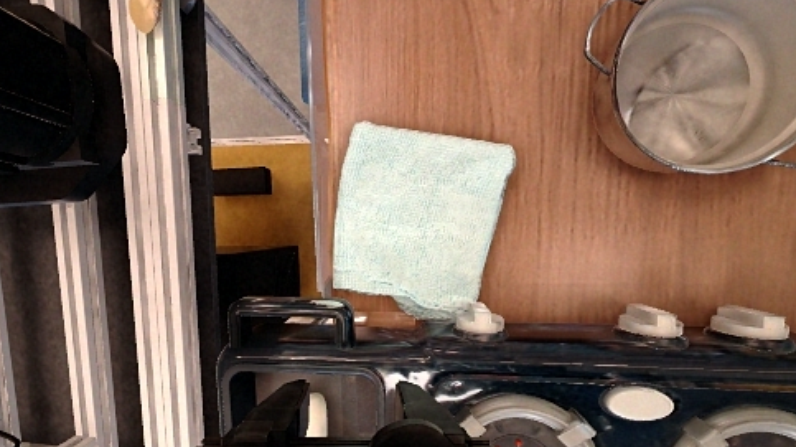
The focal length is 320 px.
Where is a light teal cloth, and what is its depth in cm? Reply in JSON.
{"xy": [435, 261], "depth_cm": 20.7}
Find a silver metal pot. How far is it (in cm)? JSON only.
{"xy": [709, 48], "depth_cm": 18.0}
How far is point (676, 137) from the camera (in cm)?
18.7
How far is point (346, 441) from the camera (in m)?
0.110
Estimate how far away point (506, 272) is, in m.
0.210
